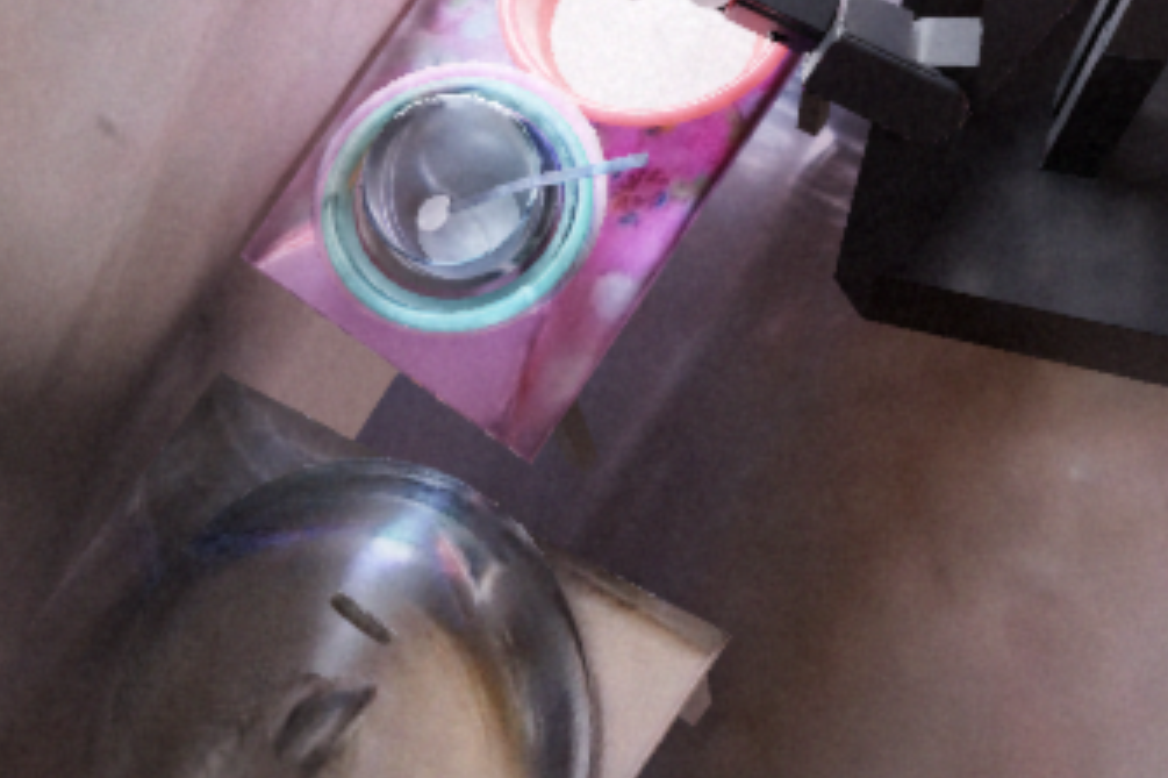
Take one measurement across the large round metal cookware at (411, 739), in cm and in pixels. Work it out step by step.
Real size ≈ 56.4 cm
Edge pixels: (108, 739), (592, 739)
Size in the image = 592 - 108 = 484 px
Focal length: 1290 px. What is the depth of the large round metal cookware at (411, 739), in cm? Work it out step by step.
Depth = focal length * real size / size in the image = 1290 * 56.4 / 484 = 150.3 cm
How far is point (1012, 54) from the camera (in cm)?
129.8
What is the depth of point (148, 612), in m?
1.555
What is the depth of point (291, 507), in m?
1.553
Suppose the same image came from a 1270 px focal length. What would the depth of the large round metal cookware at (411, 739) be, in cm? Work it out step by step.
Depth = focal length * real size / size in the image = 1270 * 56.4 / 484 = 148.0 cm
